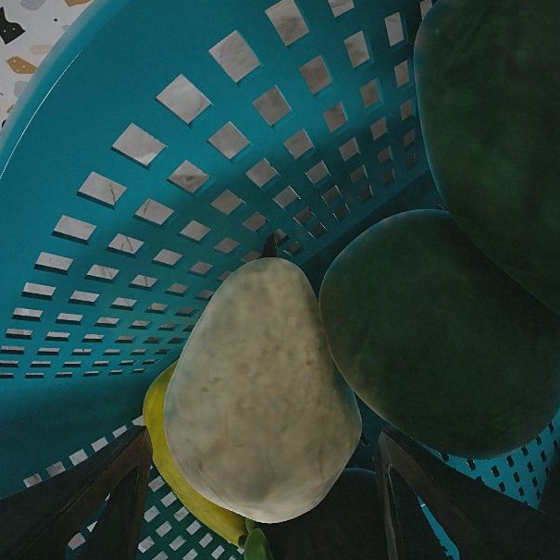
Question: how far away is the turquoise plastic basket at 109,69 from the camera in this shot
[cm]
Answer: 2.6 centimeters

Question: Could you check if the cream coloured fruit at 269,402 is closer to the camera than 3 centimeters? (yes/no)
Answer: No

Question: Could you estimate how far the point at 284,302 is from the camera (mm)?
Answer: 74 millimeters

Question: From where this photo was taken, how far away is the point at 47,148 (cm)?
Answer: 2.9 centimeters

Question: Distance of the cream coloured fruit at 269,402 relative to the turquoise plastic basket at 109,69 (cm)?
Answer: 7.2 centimeters

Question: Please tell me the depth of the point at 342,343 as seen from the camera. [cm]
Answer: 6.5 centimeters

